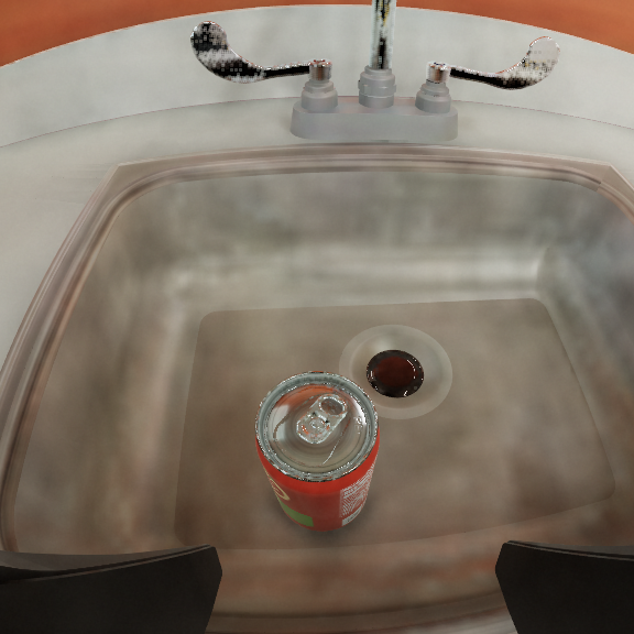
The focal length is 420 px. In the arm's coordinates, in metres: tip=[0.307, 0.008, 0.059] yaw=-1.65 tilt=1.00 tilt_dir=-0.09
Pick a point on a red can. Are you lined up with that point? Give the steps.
Red can: at (318, 447)
Going straight down, the gripper lands at: (346, 592)
Offset right in the image ~ -0.015 m
Offset up in the image ~ 0.057 m
Image right, in the arm's axes = (cos(yaw), sin(yaw)) = (cos(-1.65), sin(-1.65)) = (-0.079, -0.997)
Image up, in the arm's axes = (-sin(yaw), cos(yaw)) = (0.997, -0.079)
Move = offset right * image right + offset up * image up = -0.015 * (-0.079, -0.997) + 0.057 * (0.997, -0.079) = (0.058, 0.010) m
Target = tip + move = (0.307, 0.008) + (0.058, 0.010) = (0.365, 0.018) m
Length of the move = sqrt(0.058**2 + 0.010**2) = 0.059 m
Lined up (within 0.02 m)? 0.059 >= 0.02, so no
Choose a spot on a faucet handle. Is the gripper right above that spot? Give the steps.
Faucet handle: at (238, 67)
Going straight down, the gripper lands at: (346, 592)
Offset right in the image ~ -0.091 m
Offset up in the image ~ 0.323 m
Image right, in the arm's axes = (cos(yaw), sin(yaw)) = (cos(-1.65), sin(-1.65)) = (-0.079, -0.997)
Image up, in the arm's axes = (-sin(yaw), cos(yaw)) = (0.997, -0.079)
Move = offset right * image right + offset up * image up = -0.091 * (-0.079, -0.997) + 0.323 * (0.997, -0.079) = (0.329, 0.065) m
Target = tip + move = (0.307, 0.008) + (0.329, 0.065) = (0.636, 0.073) m
Length of the move = sqrt(0.329**2 + 0.065**2) = 0.335 m
Lined up (within 0.02 m)? 0.335 >= 0.02, so no
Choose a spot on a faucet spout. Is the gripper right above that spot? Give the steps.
Faucet spout: at (378, 46)
Going straight down, the gripper lands at: (346, 592)
Offset right in the image ~ 0.021 m
Offset up in the image ~ 0.345 m
Image right, in the arm's axes = (cos(yaw), sin(yaw)) = (cos(-1.65), sin(-1.65)) = (-0.079, -0.997)
Image up, in the arm's axes = (-sin(yaw), cos(yaw)) = (0.997, -0.079)
Move = offset right * image right + offset up * image up = 0.021 * (-0.079, -0.997) + 0.345 * (0.997, -0.079) = (0.342, -0.048) m
Target = tip + move = (0.307, 0.008) + (0.342, -0.048) = (0.649, -0.040) m
Length of the move = sqrt(0.342**2 + (-0.048)**2) = 0.345 m
Lined up (within 0.02 m)? 0.345 >= 0.02, so no
